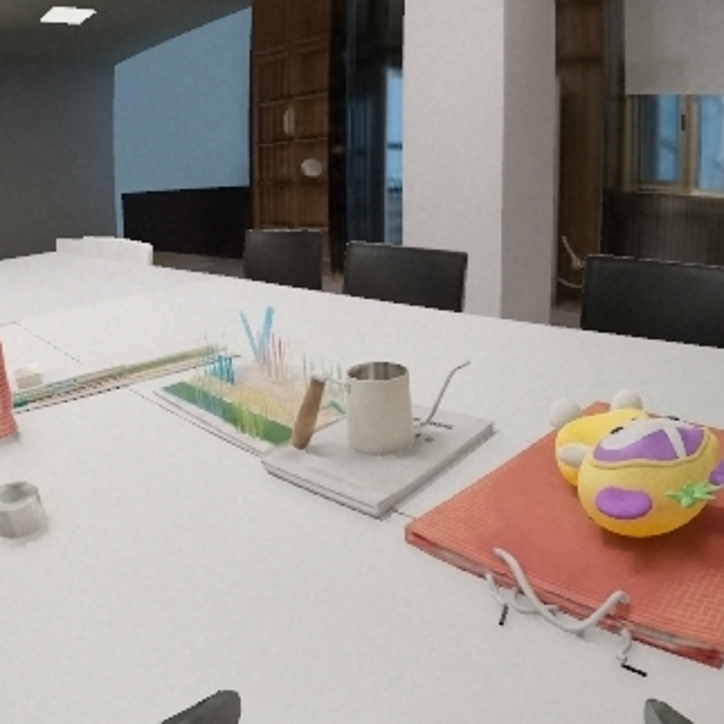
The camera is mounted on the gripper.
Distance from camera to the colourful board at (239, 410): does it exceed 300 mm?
yes
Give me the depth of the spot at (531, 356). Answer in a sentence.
The camera is separated from the spot at (531, 356) by 995 mm.
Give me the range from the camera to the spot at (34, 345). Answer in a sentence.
The scene depth at the spot at (34, 345) is 1192 mm.
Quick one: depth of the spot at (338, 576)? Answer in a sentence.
In this image, the depth of the spot at (338, 576) is roughly 470 mm.
